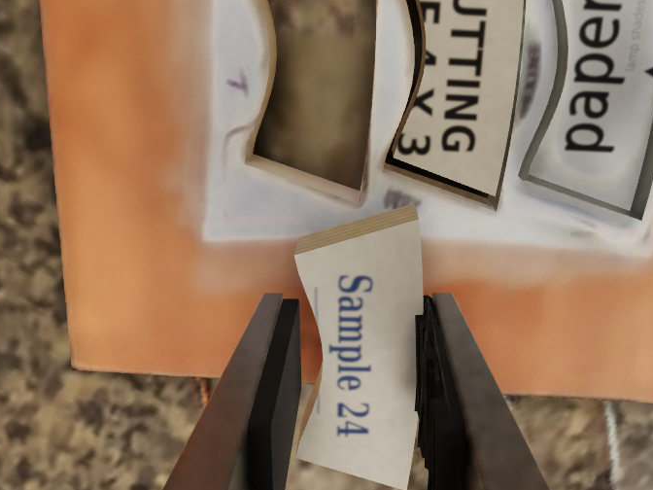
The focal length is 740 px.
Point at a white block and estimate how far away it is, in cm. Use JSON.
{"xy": [341, 435], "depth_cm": 14.0}
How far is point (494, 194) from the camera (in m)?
0.153
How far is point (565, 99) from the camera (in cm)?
14.7
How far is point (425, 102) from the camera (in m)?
0.148
